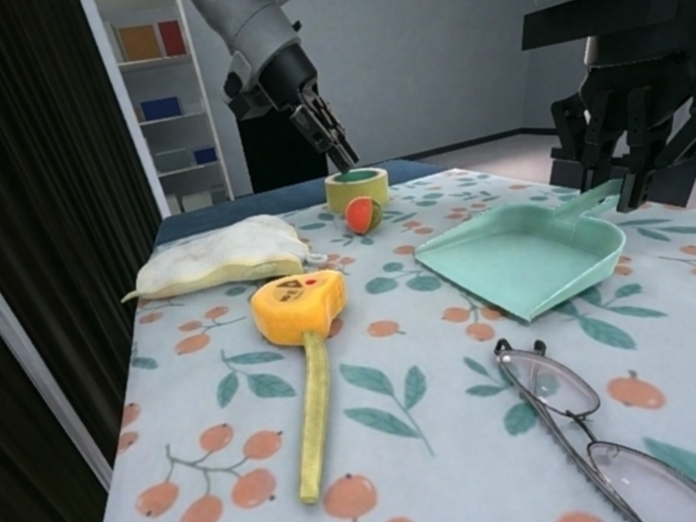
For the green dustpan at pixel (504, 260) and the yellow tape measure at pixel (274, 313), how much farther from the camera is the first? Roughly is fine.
9 cm
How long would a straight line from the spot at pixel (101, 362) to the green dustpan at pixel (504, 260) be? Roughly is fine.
84 cm
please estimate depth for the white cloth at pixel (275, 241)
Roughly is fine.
42 cm
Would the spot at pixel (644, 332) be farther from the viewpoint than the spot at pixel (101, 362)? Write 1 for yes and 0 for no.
0
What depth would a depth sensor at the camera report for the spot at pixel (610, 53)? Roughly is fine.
30 cm
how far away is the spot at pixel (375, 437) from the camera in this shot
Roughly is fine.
20 cm
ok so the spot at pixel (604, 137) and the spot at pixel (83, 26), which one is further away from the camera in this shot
the spot at pixel (83, 26)
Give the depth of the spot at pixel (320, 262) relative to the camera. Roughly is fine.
40 cm
